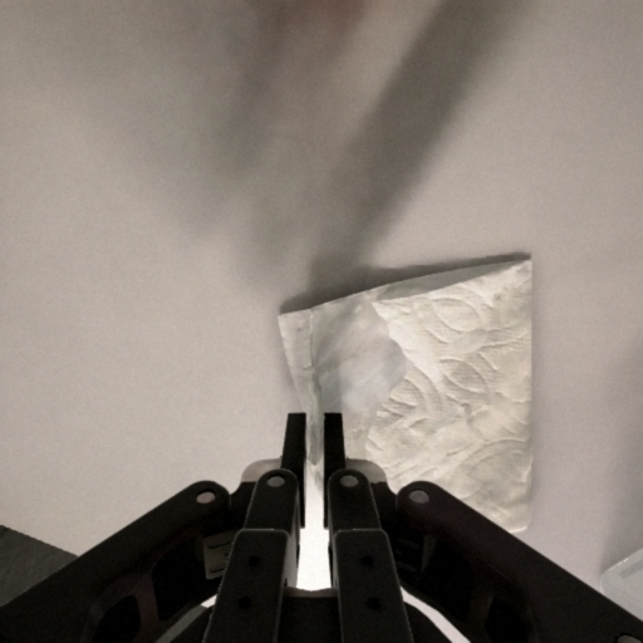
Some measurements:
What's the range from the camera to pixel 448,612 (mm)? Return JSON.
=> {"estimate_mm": 100}
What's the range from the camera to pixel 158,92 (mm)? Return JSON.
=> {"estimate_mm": 120}
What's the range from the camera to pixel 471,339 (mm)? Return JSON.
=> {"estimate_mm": 154}
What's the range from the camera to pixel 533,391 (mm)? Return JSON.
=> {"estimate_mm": 168}
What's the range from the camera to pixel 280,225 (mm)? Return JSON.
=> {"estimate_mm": 138}
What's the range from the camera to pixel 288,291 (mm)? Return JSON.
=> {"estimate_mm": 148}
